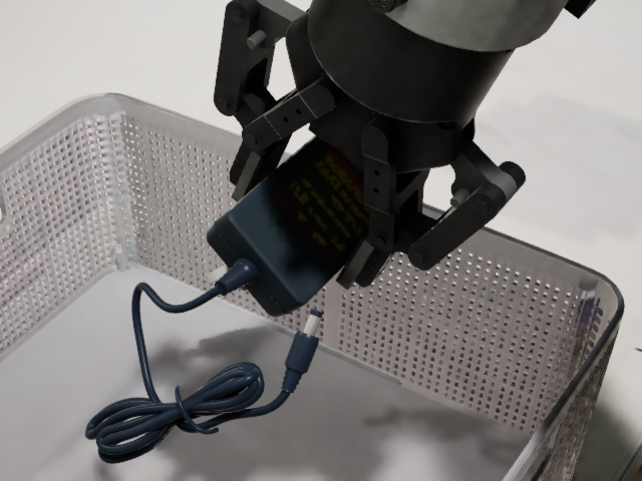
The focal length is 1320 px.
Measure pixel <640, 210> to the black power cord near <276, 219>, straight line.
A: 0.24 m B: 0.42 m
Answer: B
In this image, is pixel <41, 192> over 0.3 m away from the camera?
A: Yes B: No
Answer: A
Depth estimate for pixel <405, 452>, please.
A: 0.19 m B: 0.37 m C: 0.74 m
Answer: C
